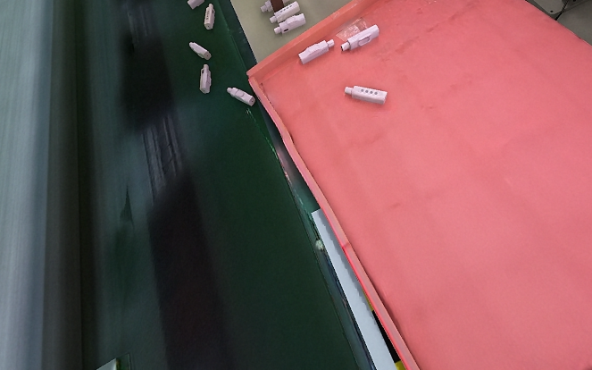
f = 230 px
(1) The pale lavender component at 316,50 to pixel 560,201, how far?
Solution: 34.8 centimeters
(2) In terms of depth, which comes first from the camera: the pale lavender component at 316,50 or pixel 434,227?
Solution: pixel 434,227
(3) How far back from the lens is pixel 548,194?
Solution: 22.0 centimeters
(4) Pixel 560,201 — depth?
Solution: 21.6 centimeters
(5) Which has more distance from the camera: pixel 543,216 or pixel 484,48?
Solution: pixel 484,48
(6) How far does the camera sit from pixel 534,96?
Solution: 24.7 centimeters
(7) Tell me how far it is between pixel 434,227 and pixel 543,216.
Solution: 10.4 centimeters
